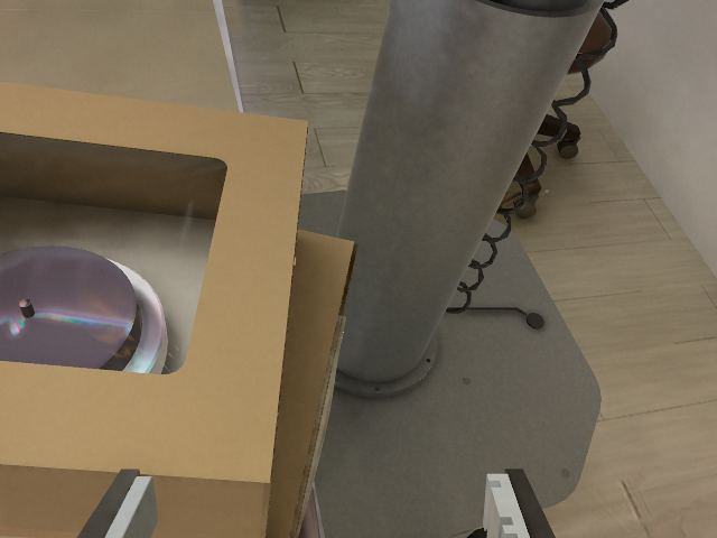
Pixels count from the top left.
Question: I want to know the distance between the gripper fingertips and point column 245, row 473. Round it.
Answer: That's about 5 cm.

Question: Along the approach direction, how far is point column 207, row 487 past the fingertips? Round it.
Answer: Approx. 4 cm.

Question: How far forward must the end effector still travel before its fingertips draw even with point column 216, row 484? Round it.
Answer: 4 cm or so.

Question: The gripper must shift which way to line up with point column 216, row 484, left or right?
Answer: Left, that's it.

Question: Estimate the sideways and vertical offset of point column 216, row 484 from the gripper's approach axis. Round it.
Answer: Go 3 cm left and 3 cm down.

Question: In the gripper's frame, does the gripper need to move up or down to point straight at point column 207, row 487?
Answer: Go down.

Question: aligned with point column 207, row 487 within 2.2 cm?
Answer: no

